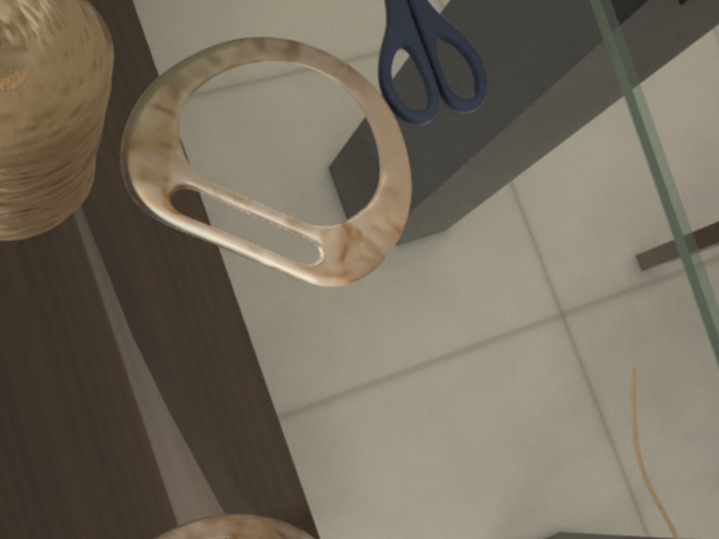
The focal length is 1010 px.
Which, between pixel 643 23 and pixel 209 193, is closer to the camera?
pixel 209 193

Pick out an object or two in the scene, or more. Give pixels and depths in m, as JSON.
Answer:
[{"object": "marbled ring handle", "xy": [380, 222], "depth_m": 0.590}, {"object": "scissors", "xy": [413, 35], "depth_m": 0.620}]

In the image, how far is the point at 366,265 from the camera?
0.583 meters

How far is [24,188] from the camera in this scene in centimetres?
45.7

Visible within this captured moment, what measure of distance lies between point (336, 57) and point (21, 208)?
0.213 metres

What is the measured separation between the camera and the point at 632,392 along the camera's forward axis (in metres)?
0.614

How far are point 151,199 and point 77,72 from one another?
0.474 ft

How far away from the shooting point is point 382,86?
0.611 meters

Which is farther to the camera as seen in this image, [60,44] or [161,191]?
[161,191]

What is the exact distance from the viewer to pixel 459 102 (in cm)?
61.9

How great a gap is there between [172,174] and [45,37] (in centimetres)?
15.4

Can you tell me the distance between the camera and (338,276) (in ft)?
1.895

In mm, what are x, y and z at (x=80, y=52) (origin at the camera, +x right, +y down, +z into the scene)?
(-115, -90, 426)

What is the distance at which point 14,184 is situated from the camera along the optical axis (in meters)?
0.452

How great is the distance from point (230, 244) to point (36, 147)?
0.163m

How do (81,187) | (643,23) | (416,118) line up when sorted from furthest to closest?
(643,23) > (416,118) > (81,187)

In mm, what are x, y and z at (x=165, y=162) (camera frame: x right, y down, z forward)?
(-107, -59, 569)

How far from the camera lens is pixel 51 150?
42.5 cm
